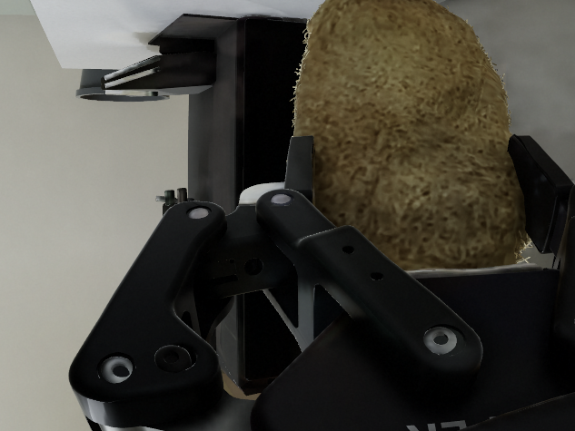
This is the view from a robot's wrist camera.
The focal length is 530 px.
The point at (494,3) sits 9 in from the camera.
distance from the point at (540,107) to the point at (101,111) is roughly 43 in
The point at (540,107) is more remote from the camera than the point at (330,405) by 6 in.
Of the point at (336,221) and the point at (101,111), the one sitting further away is the point at (101,111).
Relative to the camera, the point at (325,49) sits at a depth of 7 in.
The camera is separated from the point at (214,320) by 5 in.
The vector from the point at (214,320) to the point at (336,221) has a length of 2 in.
